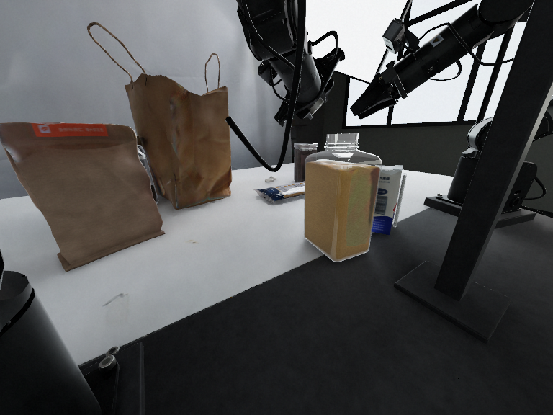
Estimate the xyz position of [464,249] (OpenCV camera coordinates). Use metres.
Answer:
(0.160, 0.036, 0.165)

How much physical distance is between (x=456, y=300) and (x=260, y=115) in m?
1.086

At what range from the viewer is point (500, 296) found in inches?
7.09

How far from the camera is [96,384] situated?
12.0 cm

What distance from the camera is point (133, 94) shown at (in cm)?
42.6

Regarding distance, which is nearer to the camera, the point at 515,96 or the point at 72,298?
the point at 515,96

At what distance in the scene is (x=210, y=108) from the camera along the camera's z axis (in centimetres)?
40.6

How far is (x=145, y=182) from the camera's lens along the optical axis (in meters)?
0.295

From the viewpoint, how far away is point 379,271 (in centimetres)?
22.4

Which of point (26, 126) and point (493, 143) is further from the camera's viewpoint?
point (26, 126)

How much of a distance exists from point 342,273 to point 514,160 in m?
0.166

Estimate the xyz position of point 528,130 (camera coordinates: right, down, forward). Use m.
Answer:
(0.162, -0.049, 0.124)

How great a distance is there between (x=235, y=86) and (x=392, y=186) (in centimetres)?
96.5

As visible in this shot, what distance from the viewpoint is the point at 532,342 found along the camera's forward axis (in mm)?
147

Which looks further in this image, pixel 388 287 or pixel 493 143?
pixel 388 287

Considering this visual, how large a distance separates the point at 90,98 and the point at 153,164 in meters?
0.558

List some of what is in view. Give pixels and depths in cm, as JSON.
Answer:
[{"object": "brown packet", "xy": [104, 218], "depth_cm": 26.1}, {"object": "brown paper bag", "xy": [173, 148], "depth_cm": 39.6}, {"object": "bottle", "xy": [341, 235], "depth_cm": 22.4}]

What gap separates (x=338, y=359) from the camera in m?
0.139
